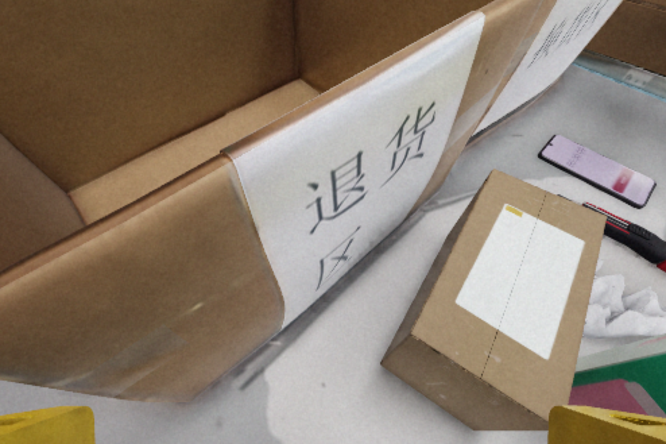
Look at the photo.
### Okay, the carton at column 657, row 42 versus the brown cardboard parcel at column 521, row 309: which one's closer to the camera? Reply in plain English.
I'd say the brown cardboard parcel.

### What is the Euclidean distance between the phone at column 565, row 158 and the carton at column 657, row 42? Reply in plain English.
Roughly 73.0 cm.

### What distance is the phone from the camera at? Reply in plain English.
It's about 53.5 cm away.

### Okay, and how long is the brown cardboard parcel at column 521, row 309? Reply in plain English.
Looks like 24.2 cm.

